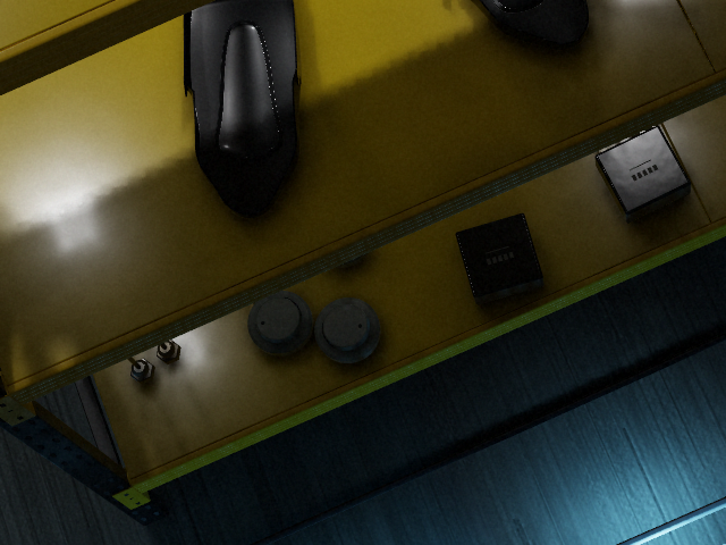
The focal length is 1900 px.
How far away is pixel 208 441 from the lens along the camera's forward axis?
9.205ft

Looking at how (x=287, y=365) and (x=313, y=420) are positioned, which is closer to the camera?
(x=287, y=365)

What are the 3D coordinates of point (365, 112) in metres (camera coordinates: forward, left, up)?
(2.342, -0.004, 0.197)

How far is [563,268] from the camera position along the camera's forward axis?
2.806m

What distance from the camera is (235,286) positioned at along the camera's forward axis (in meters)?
2.297

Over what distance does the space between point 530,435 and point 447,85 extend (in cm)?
81.0

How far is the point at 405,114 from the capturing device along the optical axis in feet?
7.656

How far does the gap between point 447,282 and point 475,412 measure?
269 mm

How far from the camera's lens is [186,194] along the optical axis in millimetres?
2344

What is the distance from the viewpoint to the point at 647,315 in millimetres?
3000

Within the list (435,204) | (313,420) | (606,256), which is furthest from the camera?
(313,420)

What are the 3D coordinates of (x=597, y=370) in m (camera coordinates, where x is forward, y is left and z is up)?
(2.984, -0.368, -0.154)

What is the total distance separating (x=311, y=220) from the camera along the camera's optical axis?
230.8 centimetres

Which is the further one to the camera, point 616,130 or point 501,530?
point 501,530

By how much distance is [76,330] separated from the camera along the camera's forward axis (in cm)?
231.0

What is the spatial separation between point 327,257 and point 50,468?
954 millimetres

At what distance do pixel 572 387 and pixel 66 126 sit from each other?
0.983 m

